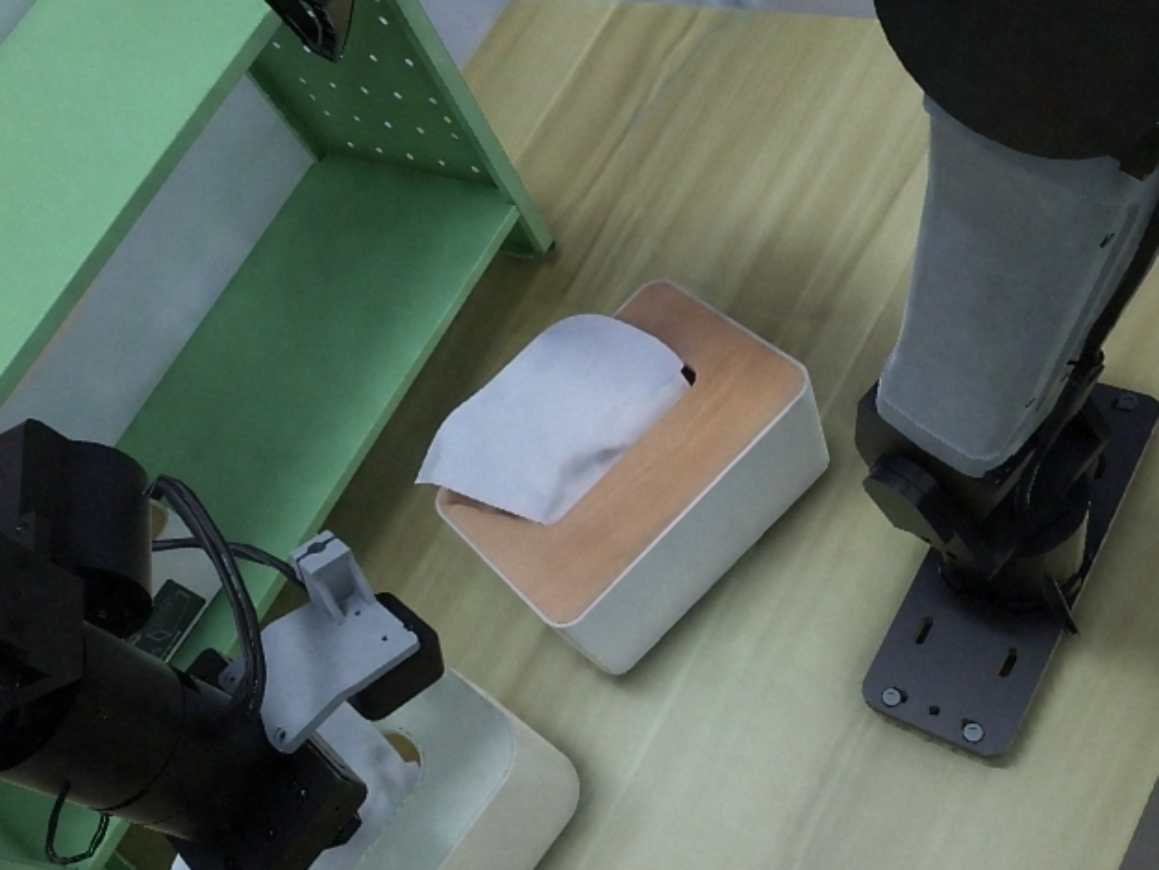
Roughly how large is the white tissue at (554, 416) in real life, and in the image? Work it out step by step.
Physical size ≈ 12.3 cm
Opposite edges: (475, 497), (640, 330)
Size in the image = √((640 − 475)² + (497 − 330)²) = 235 px
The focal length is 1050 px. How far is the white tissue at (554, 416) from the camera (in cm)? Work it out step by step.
Distance from the camera = focal length × physical size / size in the image = 1050 × 12.3 / 235 = 55.0 cm
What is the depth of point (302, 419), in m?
0.67
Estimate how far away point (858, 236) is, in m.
0.65
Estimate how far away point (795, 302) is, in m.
0.65
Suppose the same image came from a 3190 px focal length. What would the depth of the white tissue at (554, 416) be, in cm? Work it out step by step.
Distance from the camera = focal length × physical size / size in the image = 3190 × 12.3 / 235 = 167.0 cm
